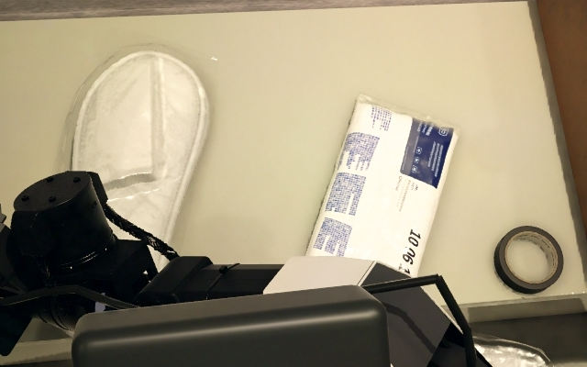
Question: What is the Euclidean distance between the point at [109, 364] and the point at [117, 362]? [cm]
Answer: 0.3 cm

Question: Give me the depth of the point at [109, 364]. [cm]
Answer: 30.4 cm

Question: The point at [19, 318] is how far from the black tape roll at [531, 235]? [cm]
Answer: 46.7 cm

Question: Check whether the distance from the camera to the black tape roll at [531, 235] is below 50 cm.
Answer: no

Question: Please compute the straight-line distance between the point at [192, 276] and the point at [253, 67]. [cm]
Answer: 33.9 cm

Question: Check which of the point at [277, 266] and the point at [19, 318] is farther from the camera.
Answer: the point at [19, 318]

